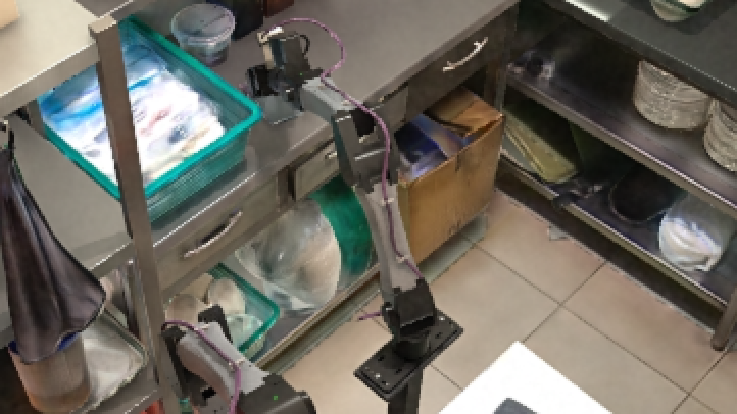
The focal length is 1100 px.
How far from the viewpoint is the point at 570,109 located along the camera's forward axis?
289.6 centimetres

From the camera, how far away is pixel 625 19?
102.61 inches

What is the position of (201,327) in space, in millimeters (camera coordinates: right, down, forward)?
(-222, 160, 1459)

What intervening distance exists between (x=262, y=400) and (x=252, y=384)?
0.121 ft

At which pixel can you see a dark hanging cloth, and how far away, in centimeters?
(37,257), 159.6 centimeters

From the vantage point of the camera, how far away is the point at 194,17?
240.6cm

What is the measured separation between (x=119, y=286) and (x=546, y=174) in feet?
4.57

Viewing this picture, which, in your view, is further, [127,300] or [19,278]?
[127,300]

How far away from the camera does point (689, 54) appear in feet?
8.30

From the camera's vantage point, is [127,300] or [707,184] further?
[707,184]

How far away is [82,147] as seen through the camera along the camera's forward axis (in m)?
2.13

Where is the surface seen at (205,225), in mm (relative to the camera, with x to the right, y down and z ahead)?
(-328, 37, 2208)

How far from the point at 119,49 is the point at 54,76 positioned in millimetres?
107

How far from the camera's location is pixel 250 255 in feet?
8.62

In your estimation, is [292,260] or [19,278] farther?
[292,260]

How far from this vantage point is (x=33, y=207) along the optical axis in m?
1.55

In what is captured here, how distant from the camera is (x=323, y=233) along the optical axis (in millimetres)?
2643

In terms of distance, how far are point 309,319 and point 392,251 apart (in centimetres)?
95.1
